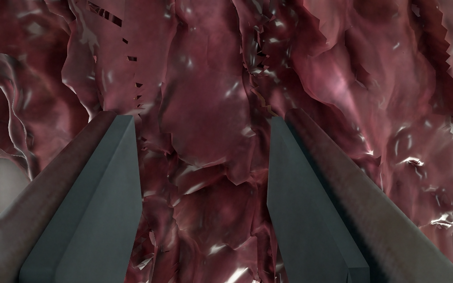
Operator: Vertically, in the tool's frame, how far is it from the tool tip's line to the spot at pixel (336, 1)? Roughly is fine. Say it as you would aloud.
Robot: Up: three centimetres
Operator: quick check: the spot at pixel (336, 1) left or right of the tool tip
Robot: Right
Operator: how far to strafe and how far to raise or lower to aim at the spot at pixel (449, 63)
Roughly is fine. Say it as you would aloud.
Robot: Right: six centimetres and up: two centimetres
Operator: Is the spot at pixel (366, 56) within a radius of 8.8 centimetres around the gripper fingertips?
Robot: Yes
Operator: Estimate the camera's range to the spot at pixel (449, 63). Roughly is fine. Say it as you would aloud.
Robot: Nine centimetres
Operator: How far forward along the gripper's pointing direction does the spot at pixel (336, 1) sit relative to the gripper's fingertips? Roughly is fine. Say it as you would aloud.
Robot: One centimetre
